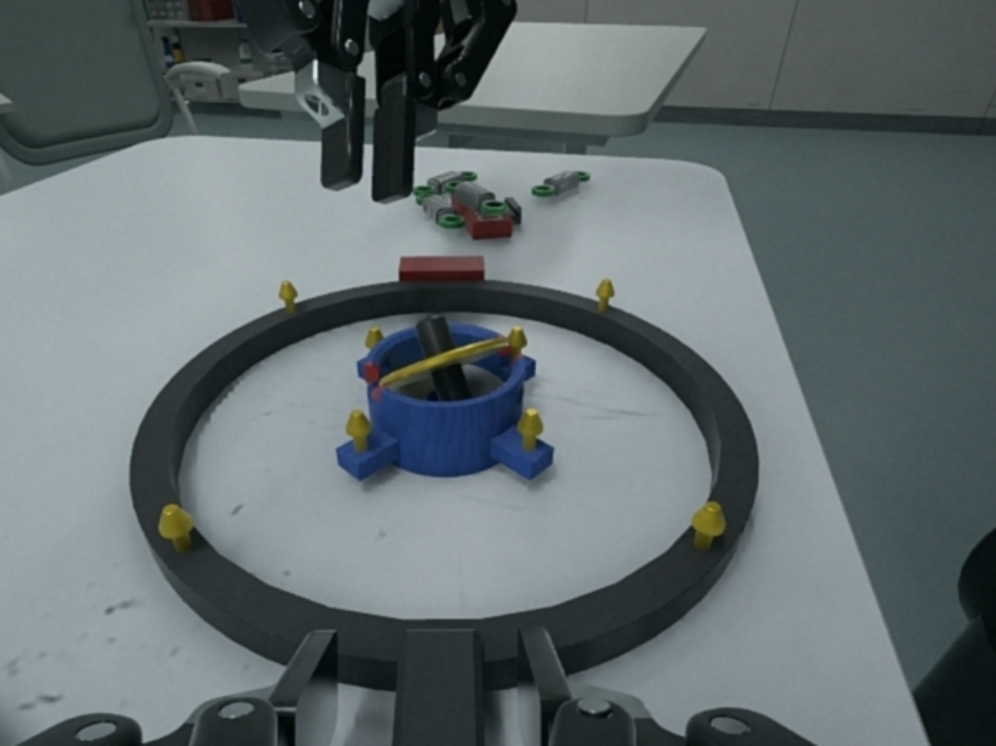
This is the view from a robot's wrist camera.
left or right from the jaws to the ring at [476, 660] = right
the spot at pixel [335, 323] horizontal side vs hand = left
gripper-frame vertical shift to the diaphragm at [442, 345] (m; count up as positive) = 0.082
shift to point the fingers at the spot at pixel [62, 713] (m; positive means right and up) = [-0.094, -0.018]
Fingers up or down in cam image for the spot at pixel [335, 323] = up
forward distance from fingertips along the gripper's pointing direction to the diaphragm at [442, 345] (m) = 0.087
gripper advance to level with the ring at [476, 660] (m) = 0.007
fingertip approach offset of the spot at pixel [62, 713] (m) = 0.018
